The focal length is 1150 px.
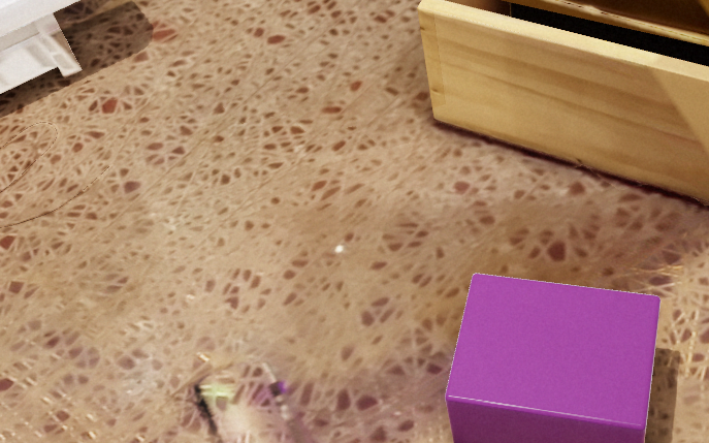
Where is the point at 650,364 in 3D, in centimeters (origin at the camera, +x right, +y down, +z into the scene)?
(11.9, 5.7, 46.0)

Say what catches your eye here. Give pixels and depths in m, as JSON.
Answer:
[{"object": "wooden crate", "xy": [645, 118], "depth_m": 0.531}]

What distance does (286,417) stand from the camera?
523mm

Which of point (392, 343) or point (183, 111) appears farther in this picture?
point (183, 111)

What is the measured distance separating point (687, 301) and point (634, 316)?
66 mm

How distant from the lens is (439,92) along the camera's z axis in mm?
592

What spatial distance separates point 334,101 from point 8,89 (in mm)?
192

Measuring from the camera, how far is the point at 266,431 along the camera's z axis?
52.0 cm

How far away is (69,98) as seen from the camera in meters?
0.668

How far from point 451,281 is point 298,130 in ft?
0.432

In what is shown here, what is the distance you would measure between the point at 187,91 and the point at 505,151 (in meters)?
0.188

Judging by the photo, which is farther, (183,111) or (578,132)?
(183,111)

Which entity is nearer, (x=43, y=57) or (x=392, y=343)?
(x=392, y=343)

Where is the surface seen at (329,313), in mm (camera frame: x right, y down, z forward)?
(-12, 44, 553)

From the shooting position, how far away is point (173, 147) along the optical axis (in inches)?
24.91

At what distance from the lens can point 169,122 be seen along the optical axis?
0.644 metres

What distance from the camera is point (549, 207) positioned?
570 mm

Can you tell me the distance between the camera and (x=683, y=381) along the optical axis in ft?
1.651
